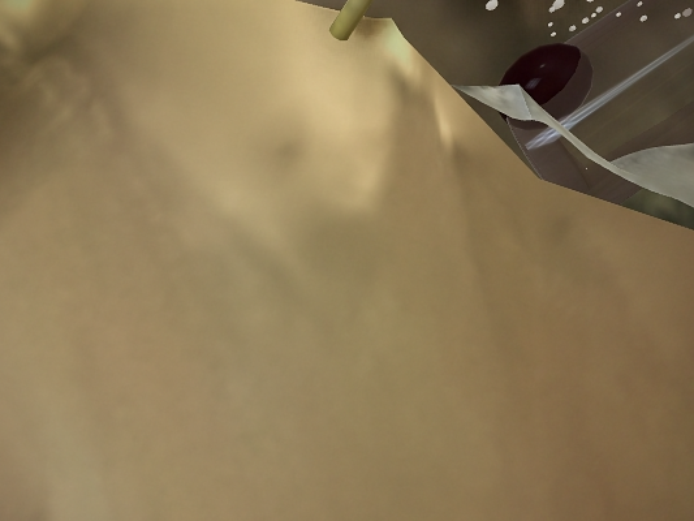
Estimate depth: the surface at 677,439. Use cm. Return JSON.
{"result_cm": 28.9}
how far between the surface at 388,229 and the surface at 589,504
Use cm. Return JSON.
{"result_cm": 5.8}
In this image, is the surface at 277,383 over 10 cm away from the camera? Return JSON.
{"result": true}
